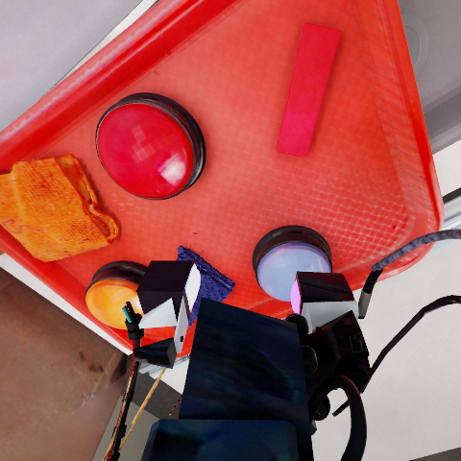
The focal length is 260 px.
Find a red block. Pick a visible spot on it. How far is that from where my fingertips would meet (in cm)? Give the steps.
Where the fingertips would meet: at (246, 276), depth ≈ 16.1 cm
Red block: at (316, 77), depth ≈ 18.0 cm
Ahead = object depth − fingertip depth = 18.0 − 16.1 = 1.9 cm
Right of the fingertips ≈ 4.8 cm
Down from the fingertips ≈ -13.5 cm
Total distance = √(ahead² + right² + down²) = √(1.9² + 4.8² + (-13.5)²) = 14.5 cm
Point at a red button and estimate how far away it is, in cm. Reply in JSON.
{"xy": [160, 146], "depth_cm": 18.2}
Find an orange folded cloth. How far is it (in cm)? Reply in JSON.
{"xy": [34, 202], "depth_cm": 22.0}
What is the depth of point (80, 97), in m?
0.187
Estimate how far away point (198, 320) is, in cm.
6.7
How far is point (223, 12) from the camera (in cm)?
17.3
